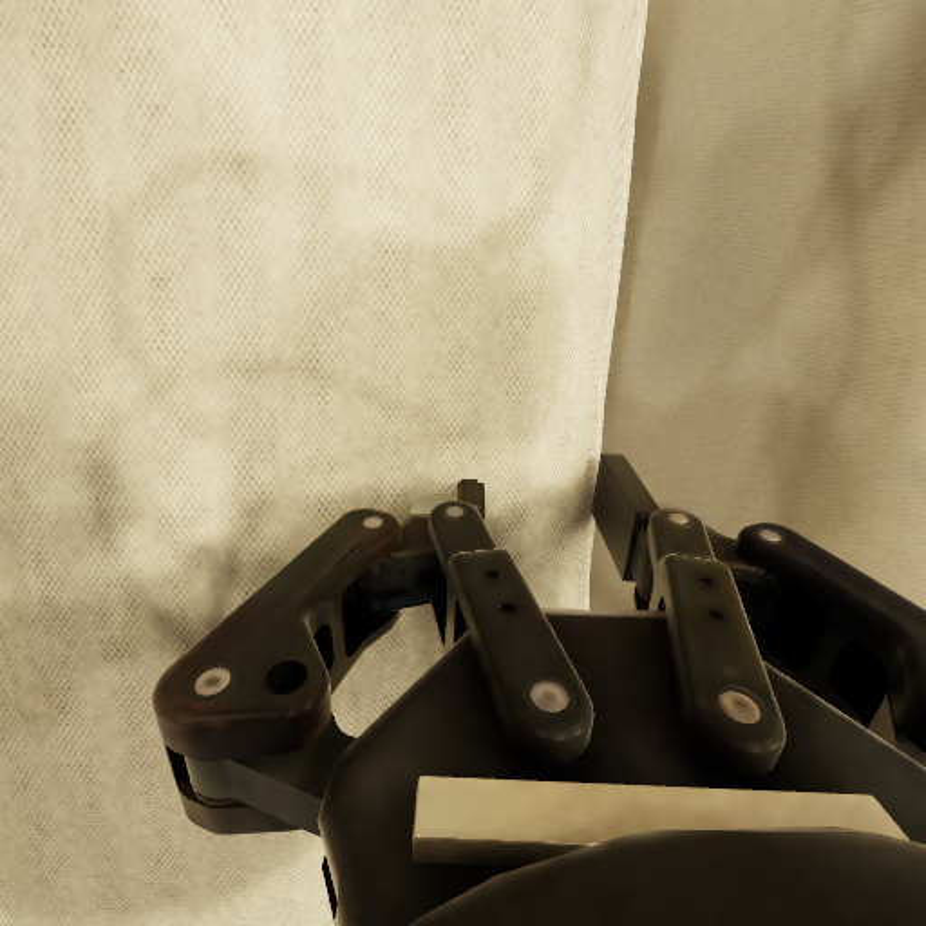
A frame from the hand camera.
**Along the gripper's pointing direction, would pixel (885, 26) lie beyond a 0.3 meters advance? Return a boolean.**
False

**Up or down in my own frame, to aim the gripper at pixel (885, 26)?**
Up.

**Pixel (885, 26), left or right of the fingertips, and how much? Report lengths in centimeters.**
Right: 20.2 centimeters.

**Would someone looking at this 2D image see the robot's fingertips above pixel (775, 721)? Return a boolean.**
True.

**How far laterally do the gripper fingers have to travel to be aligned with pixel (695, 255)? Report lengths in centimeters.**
Right: 14.7 centimeters.

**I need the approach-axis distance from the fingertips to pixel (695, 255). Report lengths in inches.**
About 10.5 inches.

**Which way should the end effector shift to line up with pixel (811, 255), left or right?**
Right.

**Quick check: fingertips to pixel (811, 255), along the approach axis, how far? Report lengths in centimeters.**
About 19.5 centimeters.

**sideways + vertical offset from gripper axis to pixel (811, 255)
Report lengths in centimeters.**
Right: 18.9 centimeters; up: 5.5 centimeters.

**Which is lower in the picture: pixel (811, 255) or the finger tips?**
The finger tips.

